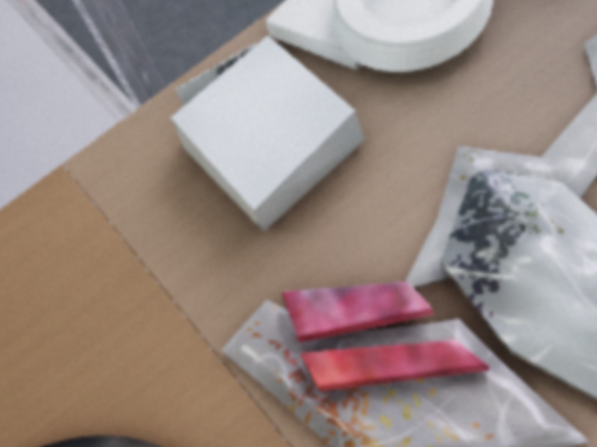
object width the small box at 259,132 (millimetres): 105
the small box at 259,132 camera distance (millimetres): 510
